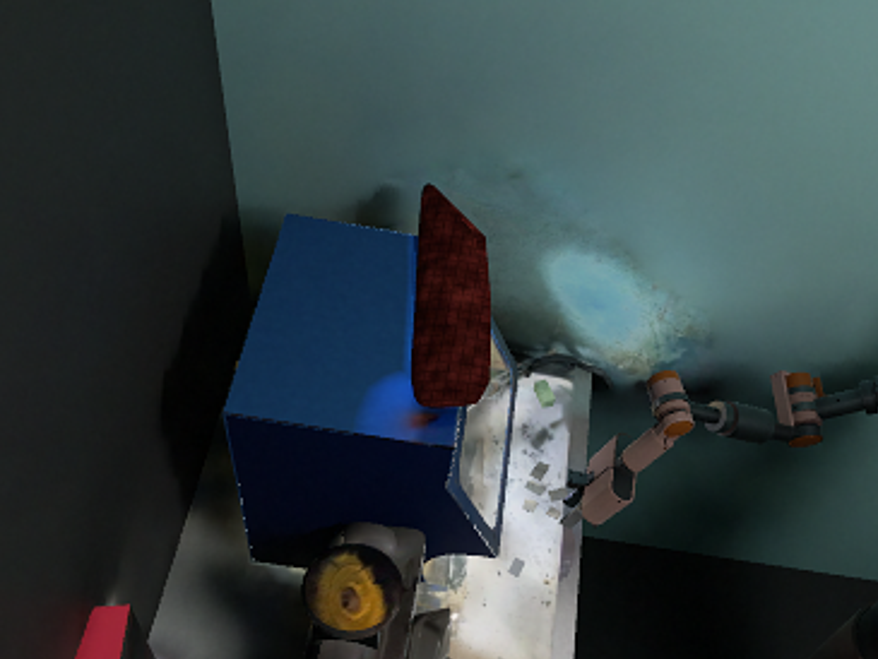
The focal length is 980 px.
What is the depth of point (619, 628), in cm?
250.1
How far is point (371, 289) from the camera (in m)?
1.437
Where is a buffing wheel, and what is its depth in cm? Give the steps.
Position in the image: (342, 585)
Opposite edges: (300, 591), (404, 591)
Size in the image = 404 - 300 = 104 px
Physical size ~ 13.9 cm
Depth = focal length * physical size / size in the image = 980 * 13.9 / 104 = 131.0 cm
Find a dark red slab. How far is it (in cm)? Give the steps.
Position in the image: (448, 236)
Opposite edges: (414, 295), (490, 295)
Size in the image = 490 - 414 = 76 px
Physical size ~ 11.2 cm
Depth = focal length * physical size / size in the image = 980 * 11.2 / 76 = 144.4 cm
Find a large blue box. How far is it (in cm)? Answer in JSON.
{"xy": [349, 453], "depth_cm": 134.1}
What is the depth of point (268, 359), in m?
1.345
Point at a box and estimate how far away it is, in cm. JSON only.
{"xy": [109, 645], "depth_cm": 127.6}
